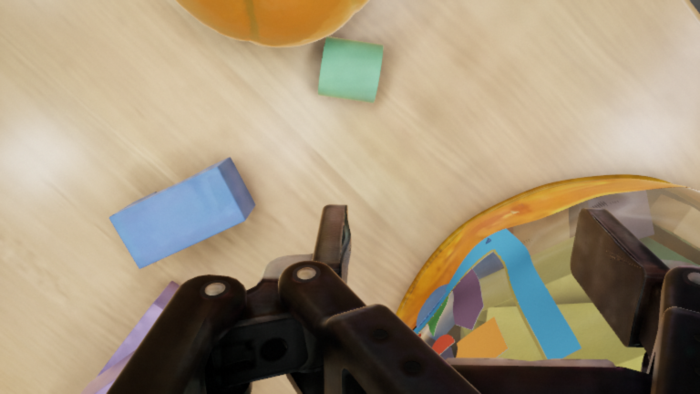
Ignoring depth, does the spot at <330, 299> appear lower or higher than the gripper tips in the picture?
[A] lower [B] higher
A
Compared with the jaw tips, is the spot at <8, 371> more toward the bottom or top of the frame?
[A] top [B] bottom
B
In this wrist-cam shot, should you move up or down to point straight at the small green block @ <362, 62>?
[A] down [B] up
B
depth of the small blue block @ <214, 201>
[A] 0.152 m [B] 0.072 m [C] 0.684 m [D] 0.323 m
D
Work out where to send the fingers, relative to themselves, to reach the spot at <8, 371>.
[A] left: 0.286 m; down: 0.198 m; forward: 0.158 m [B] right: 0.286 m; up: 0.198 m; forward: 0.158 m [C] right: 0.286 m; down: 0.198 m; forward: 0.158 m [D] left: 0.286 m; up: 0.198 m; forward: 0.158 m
A
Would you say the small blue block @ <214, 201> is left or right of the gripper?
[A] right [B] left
B
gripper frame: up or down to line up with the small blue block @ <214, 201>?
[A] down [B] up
A
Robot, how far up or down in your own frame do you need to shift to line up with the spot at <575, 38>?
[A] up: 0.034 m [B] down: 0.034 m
A
